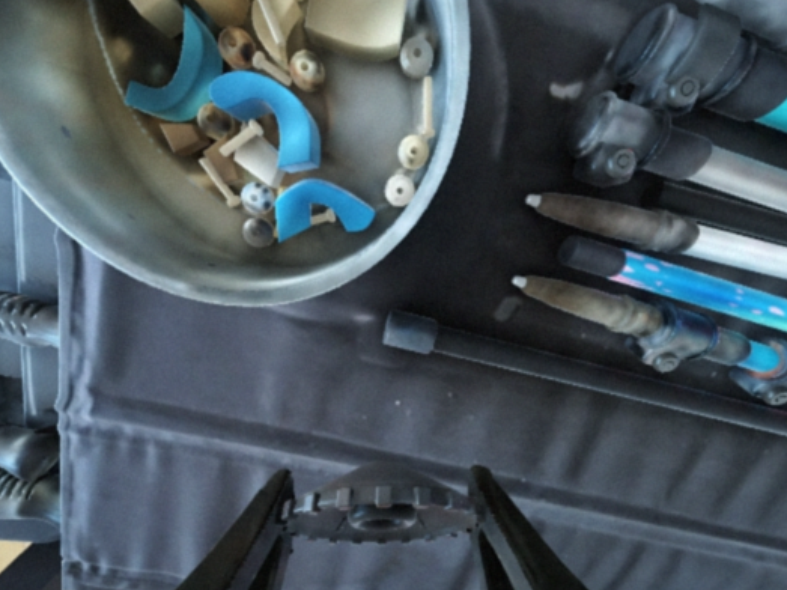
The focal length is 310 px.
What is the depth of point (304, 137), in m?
0.117
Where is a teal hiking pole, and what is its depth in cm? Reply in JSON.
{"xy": [670, 50], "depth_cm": 11.3}
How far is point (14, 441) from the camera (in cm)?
21.9
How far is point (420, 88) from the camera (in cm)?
13.1
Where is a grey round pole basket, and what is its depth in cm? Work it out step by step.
Pixel: (354, 513)
Opposite edges: (286, 502), (478, 502)
Apparent size = 478 - 286 = 192 px
Actual size ≈ 4.4 cm
Distance = focal length · actual size / apparent size = 310 · 4.4 / 192 = 7.1 cm
